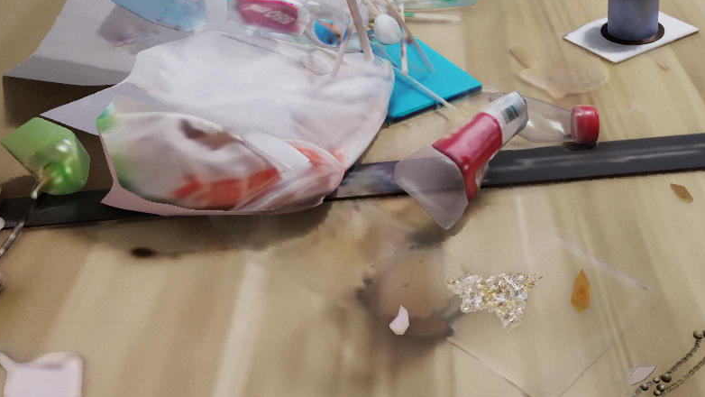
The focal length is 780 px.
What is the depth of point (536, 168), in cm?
66.4
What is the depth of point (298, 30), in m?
0.714
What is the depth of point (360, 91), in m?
0.708
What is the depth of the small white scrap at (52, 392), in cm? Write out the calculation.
Actual span: about 5.4 cm
Edge pixels: (3, 392), (81, 392)
Span in the image = 81 - 3 = 78 px
Depth = focal length * actual span / span in the image = 780 * 5.4 / 78 = 54.0 cm
